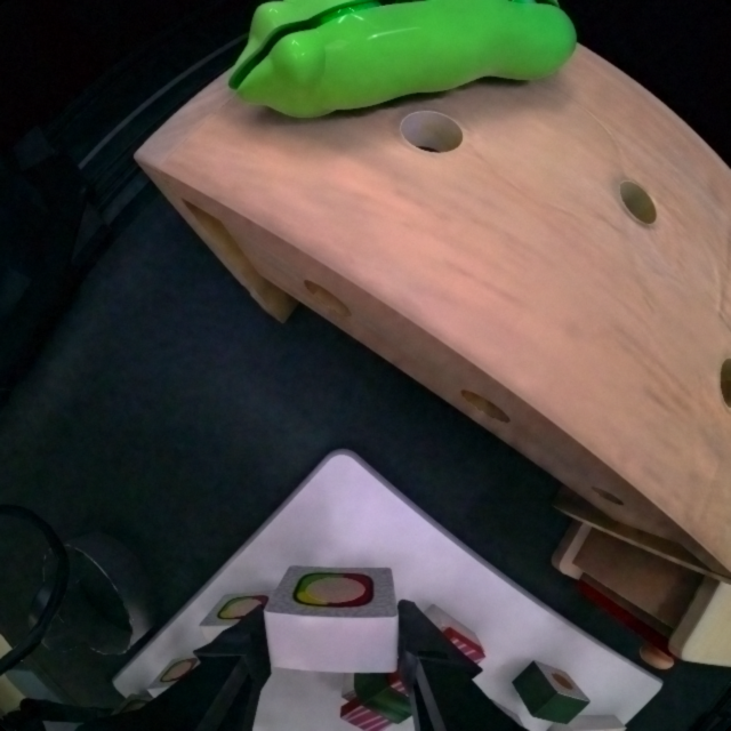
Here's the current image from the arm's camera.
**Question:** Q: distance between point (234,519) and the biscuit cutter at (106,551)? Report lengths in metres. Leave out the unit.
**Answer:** 0.088

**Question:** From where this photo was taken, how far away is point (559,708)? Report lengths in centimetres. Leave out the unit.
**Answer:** 10.7

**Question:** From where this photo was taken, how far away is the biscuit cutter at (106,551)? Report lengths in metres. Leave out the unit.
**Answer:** 0.148

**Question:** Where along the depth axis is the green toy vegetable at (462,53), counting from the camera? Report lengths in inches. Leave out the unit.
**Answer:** 1.7

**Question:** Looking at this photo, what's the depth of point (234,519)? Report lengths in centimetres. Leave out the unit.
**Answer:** 16.9

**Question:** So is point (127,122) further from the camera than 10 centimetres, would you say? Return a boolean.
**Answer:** True

